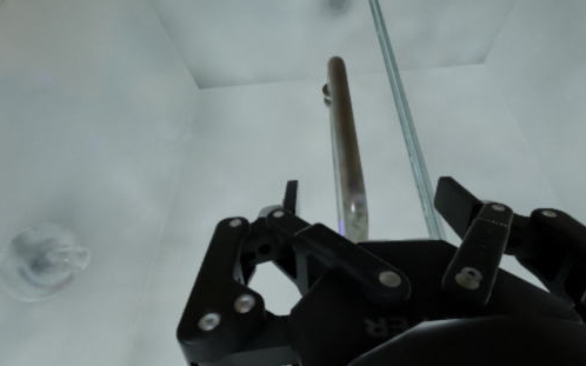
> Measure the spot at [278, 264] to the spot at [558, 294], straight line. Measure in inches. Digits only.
4.5
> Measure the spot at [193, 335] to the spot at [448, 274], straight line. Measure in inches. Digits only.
2.9
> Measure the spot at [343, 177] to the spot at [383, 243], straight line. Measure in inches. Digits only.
4.0
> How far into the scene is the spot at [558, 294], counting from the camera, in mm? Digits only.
91
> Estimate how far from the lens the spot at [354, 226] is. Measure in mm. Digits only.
182
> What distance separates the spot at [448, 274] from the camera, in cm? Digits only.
7.2
